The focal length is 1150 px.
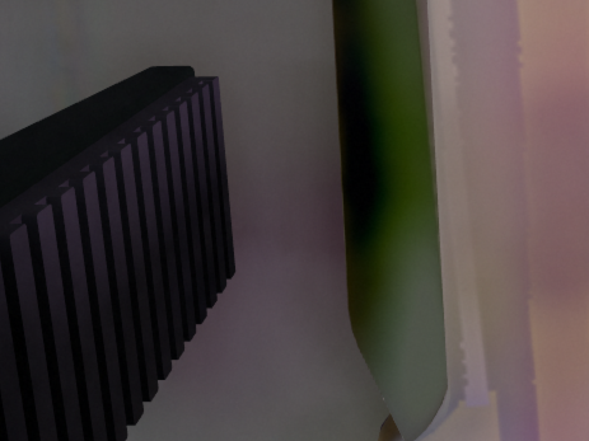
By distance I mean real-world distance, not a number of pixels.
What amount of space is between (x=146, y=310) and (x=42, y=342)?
0.070 feet

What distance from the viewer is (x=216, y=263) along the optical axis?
12.0cm

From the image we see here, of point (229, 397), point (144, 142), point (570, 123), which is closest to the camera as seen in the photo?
point (144, 142)

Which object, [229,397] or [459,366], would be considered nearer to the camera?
[459,366]

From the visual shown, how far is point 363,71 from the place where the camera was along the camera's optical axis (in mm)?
121

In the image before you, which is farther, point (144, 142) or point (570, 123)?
point (570, 123)

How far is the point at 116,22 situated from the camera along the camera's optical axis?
139 millimetres

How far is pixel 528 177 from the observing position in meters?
0.12

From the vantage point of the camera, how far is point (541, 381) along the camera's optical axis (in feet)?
0.42

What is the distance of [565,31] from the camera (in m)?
0.12

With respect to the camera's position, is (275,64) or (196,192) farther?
(275,64)

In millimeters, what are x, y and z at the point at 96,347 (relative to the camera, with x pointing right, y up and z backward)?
(-15, -9, -87)

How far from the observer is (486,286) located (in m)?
0.12

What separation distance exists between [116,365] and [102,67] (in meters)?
0.06

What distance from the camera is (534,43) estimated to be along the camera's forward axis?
0.381ft

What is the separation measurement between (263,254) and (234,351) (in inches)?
0.55

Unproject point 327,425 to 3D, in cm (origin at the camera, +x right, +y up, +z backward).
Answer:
(0.4, -2.7, -15.1)

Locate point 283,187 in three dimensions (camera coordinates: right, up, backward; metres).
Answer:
(-0.001, 0.004, -0.142)

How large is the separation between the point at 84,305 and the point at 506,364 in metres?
0.06

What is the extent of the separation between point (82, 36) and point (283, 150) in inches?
1.07

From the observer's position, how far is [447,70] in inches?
4.67

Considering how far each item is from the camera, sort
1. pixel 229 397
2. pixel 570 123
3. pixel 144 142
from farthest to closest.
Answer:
pixel 229 397 → pixel 570 123 → pixel 144 142

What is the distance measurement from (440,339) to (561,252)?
0.02 metres
